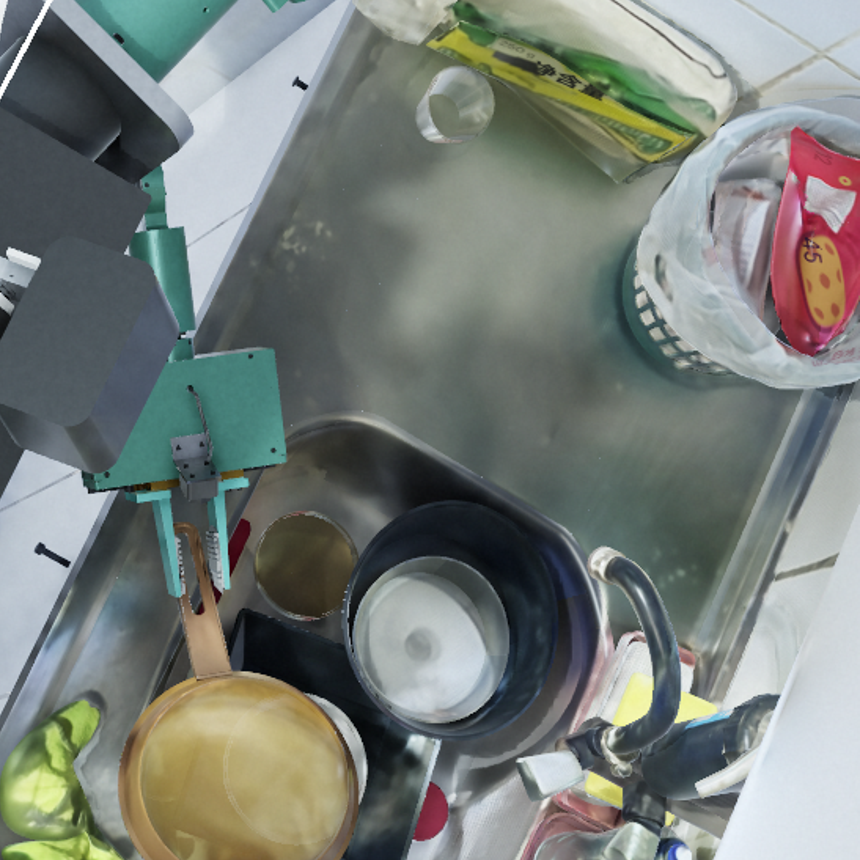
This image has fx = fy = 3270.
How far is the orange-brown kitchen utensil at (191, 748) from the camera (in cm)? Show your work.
Actual size ~ 15.2 cm
Edges: (118, 801), (285, 682)
Size in the image = sqrt((285 - 118)**2 + (801 - 682)**2) = 205 px
Distance = focal length * actual size / size in the image = 3270 * 15.2 / 205 = 242.5 cm
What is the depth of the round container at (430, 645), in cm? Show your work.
Actual size ~ 13.9 cm
Edges: (430, 556), (430, 723)
Size in the image = 723 - 556 = 167 px
Distance = focal length * actual size / size in the image = 3270 * 13.9 / 167 = 272.2 cm
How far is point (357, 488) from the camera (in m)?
2.793
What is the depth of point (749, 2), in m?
2.628
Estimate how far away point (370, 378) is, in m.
2.688
